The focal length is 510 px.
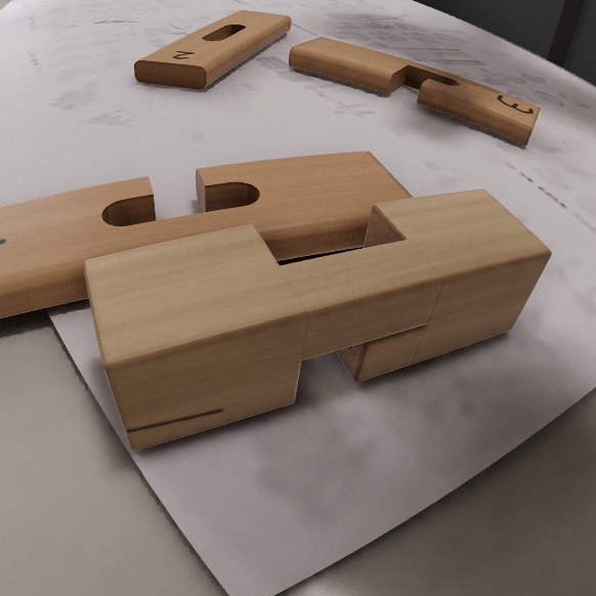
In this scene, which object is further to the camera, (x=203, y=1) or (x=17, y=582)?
(x=203, y=1)

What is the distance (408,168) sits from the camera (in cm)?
13.2

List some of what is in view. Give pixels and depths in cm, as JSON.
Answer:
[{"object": "flat notched wood board", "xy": [330, 53], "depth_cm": 17.5}]

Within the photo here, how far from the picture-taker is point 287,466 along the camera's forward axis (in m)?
0.067

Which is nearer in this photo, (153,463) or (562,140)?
(153,463)

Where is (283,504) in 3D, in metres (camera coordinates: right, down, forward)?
(-0.002, 0.027, 0.063)

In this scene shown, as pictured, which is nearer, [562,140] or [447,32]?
[562,140]

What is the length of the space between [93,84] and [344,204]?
0.119m

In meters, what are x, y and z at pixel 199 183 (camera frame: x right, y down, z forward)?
(-0.021, -0.024, 0.105)

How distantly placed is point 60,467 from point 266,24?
0.200 metres

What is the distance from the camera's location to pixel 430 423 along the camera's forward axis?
7.5 centimetres

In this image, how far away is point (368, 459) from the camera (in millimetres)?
69

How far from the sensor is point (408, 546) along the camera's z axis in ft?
0.205

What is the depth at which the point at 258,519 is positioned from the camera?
6.1 centimetres

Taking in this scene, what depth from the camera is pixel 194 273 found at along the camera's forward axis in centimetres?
6.4

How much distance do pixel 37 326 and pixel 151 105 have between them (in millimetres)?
92

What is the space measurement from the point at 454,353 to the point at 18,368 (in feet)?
0.246

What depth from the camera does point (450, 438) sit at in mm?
73
